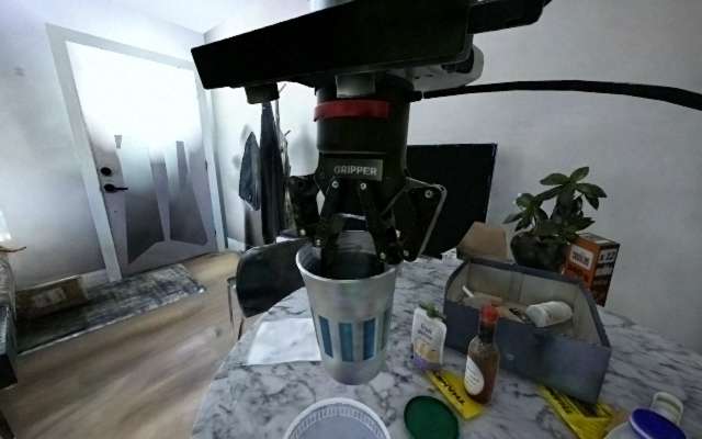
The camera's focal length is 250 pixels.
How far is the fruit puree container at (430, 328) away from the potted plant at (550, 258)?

~0.699 meters.

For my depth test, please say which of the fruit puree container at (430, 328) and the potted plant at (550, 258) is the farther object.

The potted plant.

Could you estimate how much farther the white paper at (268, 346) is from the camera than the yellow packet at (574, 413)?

~0.149 meters.

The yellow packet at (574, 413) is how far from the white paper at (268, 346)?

~0.588 meters.

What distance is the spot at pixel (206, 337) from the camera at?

~1.674 meters.

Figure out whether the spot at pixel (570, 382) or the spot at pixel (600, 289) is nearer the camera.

The spot at pixel (570, 382).

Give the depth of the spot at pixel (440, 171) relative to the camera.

~1.259 meters.

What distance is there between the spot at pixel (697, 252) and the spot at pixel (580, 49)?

~0.913 meters.

